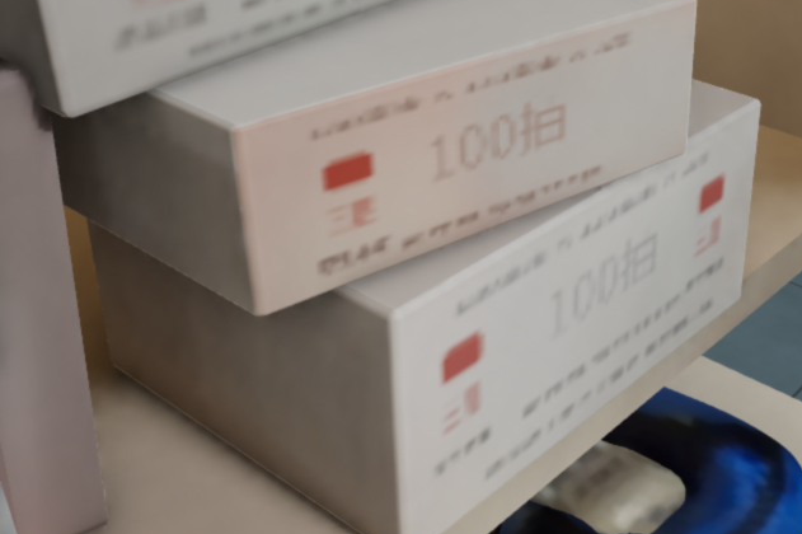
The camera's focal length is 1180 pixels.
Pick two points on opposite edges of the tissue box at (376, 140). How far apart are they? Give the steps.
Actual size ≈ 15.7 cm
Opposite edges: (107, 230), (695, 34)
Size in pixels = sqrt((695 - 107)^2 + (230 - 34)^2) = 620 px
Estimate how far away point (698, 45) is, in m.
0.526
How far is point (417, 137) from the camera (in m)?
0.266
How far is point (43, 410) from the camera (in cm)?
27.4
